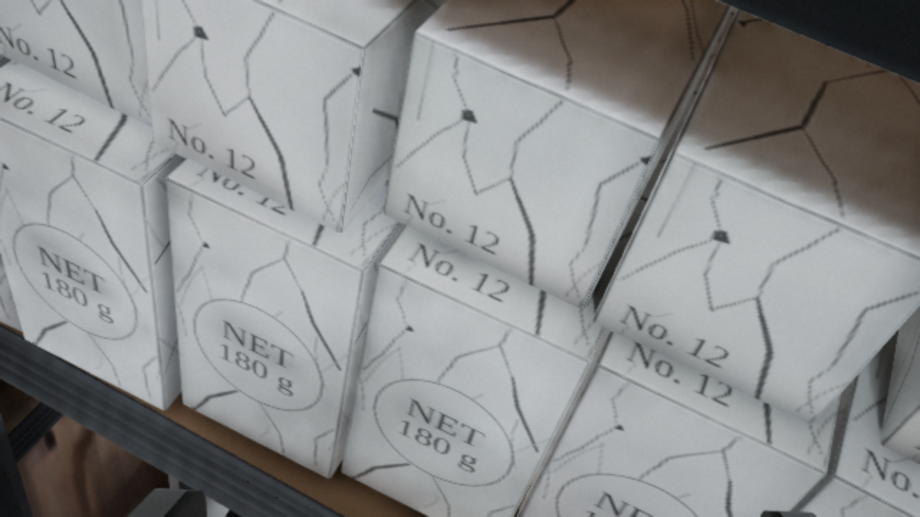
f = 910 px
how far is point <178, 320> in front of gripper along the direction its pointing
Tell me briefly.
Approximately 0.215 meters.
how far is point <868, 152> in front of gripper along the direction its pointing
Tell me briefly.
Approximately 0.127 meters.
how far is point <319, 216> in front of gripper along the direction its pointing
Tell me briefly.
Approximately 0.161 meters.
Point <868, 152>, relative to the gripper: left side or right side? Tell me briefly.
Right, judging by the image.
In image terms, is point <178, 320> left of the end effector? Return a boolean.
True
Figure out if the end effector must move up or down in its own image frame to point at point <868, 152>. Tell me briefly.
Up from the camera's view.
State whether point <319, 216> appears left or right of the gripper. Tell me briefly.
Should be left.
